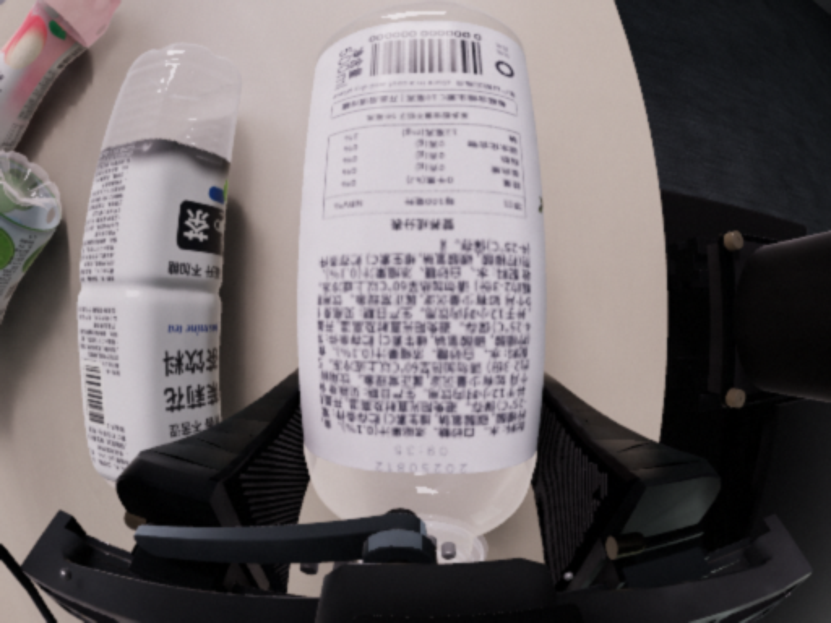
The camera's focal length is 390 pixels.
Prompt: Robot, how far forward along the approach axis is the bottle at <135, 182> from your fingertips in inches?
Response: About 0.4 inches.

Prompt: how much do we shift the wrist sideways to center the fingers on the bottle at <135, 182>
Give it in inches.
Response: 3.8 inches left.

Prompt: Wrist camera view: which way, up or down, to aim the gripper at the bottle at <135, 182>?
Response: Up.

